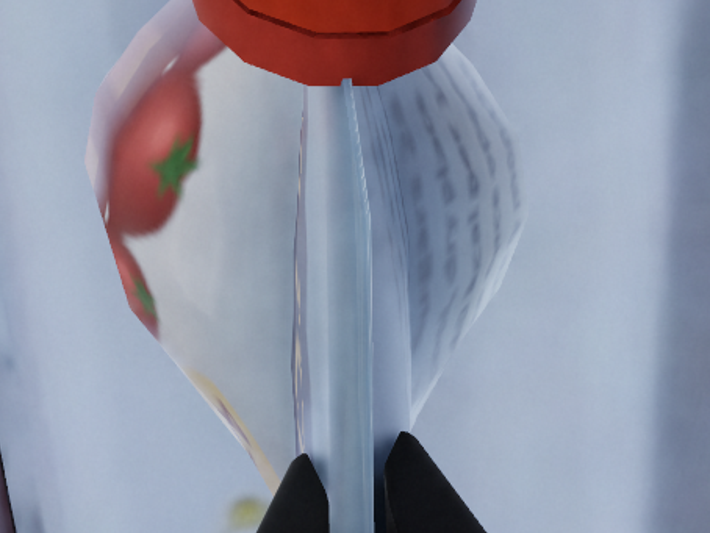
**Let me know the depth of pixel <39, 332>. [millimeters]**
270

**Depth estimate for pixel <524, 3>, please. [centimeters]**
26.5

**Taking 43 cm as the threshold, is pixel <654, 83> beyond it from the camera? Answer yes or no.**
no

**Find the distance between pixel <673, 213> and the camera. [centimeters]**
29.0

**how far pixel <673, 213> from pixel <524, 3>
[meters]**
0.064

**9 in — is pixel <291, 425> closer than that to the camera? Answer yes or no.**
yes

